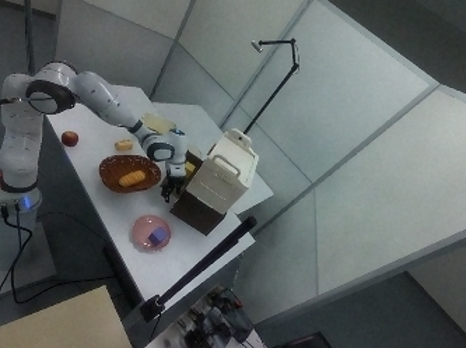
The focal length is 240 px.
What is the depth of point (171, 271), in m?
1.133
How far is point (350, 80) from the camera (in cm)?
162.1
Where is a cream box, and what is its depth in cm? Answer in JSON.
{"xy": [235, 179], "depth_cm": 111.3}
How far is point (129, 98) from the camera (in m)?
1.869
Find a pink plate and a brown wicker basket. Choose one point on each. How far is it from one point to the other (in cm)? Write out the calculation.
Pink plate: at (140, 224), depth ≈ 120.4 cm
Brown wicker basket: at (121, 169), depth ≈ 136.3 cm
Gap across the image ≈ 32.8 cm
Depth gap = 136.3 - 120.4 = 15.9 cm
Distance = √(gap across the image² + depth gap²) = √(32.8² + 15.9²) = 36.5 cm
